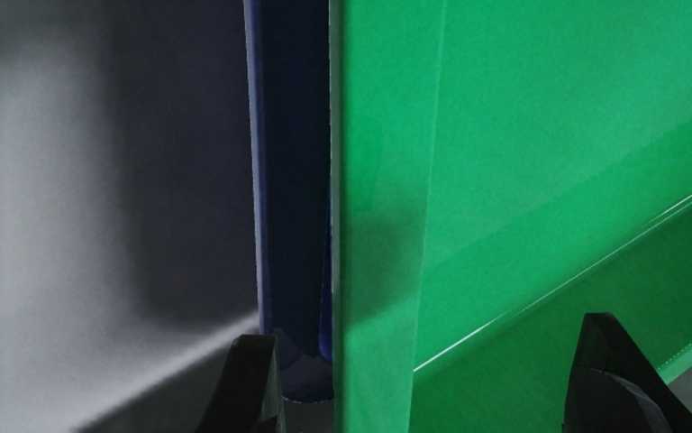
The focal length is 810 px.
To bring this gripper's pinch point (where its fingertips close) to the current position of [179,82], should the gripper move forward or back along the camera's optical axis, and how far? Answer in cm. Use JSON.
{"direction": "forward", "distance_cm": 5.0}

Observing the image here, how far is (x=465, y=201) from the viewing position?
16.0 centimetres

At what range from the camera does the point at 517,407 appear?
0.185 m

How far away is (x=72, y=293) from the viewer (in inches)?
6.36

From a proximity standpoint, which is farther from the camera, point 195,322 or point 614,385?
point 195,322

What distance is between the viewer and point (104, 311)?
172 mm

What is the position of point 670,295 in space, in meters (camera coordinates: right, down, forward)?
(0.084, 0.020, 0.211)

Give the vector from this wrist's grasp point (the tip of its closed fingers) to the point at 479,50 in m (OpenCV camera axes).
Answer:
(0.015, -0.048, 0.045)

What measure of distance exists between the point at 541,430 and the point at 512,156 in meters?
0.064

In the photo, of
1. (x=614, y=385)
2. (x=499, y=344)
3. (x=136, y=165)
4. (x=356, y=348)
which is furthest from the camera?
(x=499, y=344)

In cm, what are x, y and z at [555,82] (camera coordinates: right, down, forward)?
(4.0, -2.6, 15.7)

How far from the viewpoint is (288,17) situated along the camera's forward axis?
0.327 feet

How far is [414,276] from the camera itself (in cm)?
10.4

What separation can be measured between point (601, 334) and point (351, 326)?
31mm

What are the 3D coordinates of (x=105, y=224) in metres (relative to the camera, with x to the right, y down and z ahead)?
(-0.046, 0.001, 0.154)

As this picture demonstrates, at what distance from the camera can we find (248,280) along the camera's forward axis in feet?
0.651

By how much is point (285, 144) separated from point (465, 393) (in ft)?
0.305

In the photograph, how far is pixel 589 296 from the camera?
0.207 meters

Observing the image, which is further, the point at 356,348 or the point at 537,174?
the point at 537,174

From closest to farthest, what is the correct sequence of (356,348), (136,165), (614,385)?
(614,385), (356,348), (136,165)

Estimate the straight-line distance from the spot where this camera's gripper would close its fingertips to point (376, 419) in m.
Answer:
0.028

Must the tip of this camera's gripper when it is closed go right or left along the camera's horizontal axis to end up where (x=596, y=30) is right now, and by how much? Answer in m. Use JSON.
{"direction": "right", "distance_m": 0.041}

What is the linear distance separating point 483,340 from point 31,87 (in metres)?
0.117

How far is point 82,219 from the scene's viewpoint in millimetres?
150

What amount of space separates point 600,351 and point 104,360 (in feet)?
0.420

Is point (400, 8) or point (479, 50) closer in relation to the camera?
point (400, 8)

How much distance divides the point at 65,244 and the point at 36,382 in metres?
0.040
